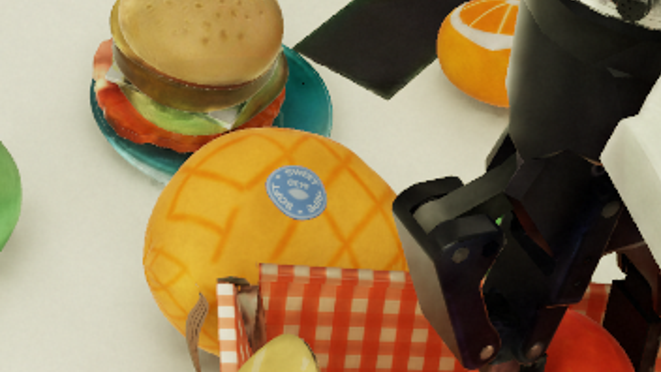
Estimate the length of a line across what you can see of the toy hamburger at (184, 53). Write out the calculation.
Real size ≈ 7.8 cm
Opposite edges: (96, 53), (283, 53)
Size in the image = 283 − 96 = 187 px
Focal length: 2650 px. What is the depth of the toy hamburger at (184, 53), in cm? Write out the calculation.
Distance = focal length × real size / size in the image = 2650 × 7.8 / 187 = 110.5 cm
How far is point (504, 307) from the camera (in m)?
0.799
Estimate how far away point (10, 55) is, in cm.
109.5
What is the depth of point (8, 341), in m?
0.968
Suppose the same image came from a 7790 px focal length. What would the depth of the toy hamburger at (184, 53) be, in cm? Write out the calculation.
Distance = focal length × real size / size in the image = 7790 × 7.8 / 187 = 324.9 cm
